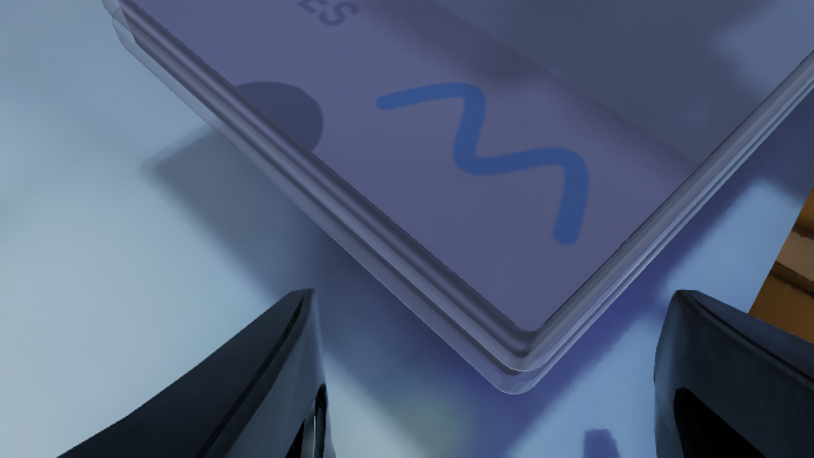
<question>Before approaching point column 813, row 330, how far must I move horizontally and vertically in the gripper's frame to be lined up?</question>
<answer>right by 0.134 metres, then down by 0.092 metres</answer>
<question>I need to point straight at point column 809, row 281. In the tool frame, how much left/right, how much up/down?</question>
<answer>right by 0.130 metres, then down by 0.074 metres</answer>
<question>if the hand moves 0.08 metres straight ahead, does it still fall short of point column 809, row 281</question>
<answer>yes</answer>
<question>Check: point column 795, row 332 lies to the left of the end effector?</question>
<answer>no</answer>
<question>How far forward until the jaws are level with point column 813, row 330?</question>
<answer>about 0.107 metres</answer>
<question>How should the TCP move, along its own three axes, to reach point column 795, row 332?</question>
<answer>right by 0.131 metres, then down by 0.096 metres, then forward by 0.111 metres</answer>
